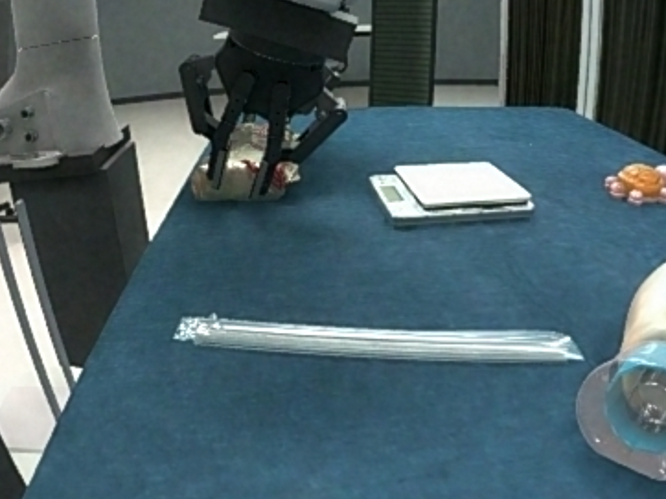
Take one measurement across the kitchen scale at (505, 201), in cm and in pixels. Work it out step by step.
Actual size ≈ 12.6 cm
Edges: (375, 198), (522, 187)
Size in the image = √((522 − 375)² + (198 − 187)²) = 147 px
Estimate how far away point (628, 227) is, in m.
0.40
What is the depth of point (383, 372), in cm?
25.6
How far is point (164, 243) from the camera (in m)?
0.40
